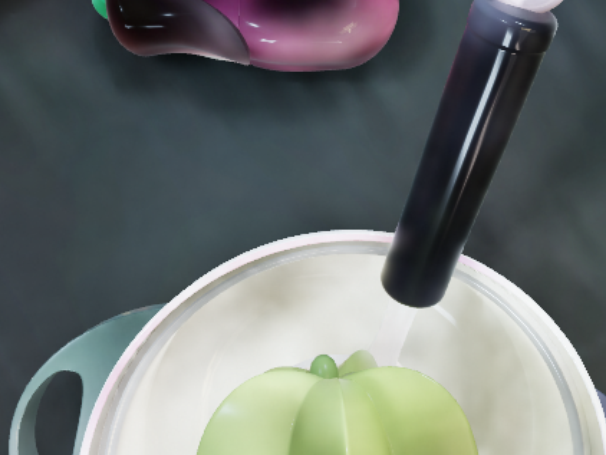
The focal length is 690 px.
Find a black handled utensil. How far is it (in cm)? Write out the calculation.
Position in the image: (425, 260)
Endpoints: (429, 133), (501, 160)
Apparent size = √((501 - 429)² + (160 - 133)²) = 77 px
Actual size ≈ 1.3 cm
Depth = focal length · actual size / apparent size = 690 · 1.3 / 77 = 11.6 cm
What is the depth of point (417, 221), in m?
0.124
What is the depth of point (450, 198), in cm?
11.9
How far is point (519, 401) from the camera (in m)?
0.196
